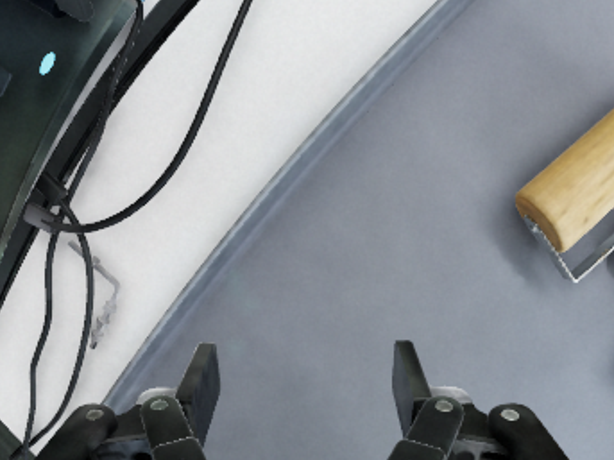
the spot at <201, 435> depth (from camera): 13.1 centimeters
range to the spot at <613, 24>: 23.0 centimeters
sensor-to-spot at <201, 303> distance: 26.5 centimeters
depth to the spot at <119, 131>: 27.0 centimeters
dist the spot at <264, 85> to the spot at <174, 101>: 5.6 centimeters
